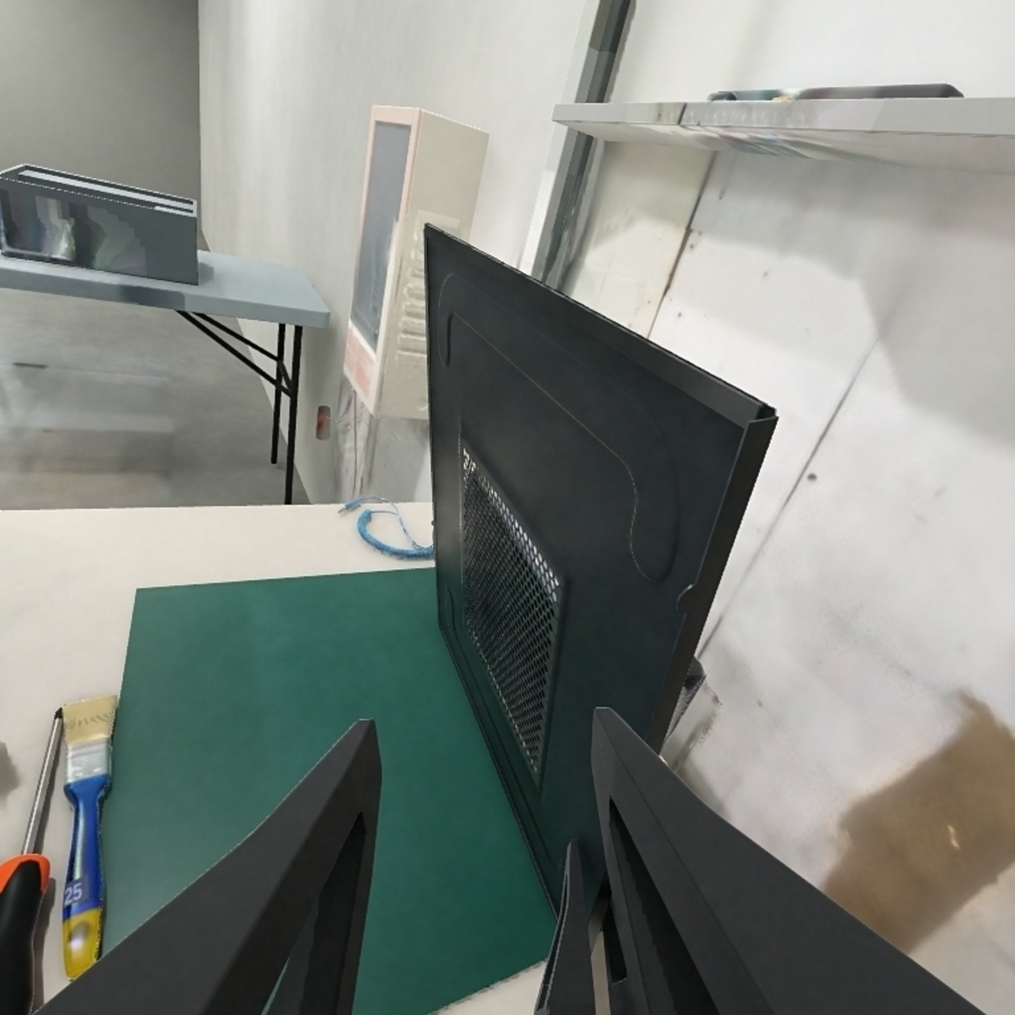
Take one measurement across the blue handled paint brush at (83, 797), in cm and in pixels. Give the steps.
Actual size ≈ 18.1 cm
Edges: (71, 979), (90, 699)
Size in the image = sqrt((90 - 71)^2 + (979 - 699)^2) = 281 px
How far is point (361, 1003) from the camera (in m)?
0.316
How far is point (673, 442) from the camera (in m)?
0.177
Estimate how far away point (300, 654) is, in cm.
51.7
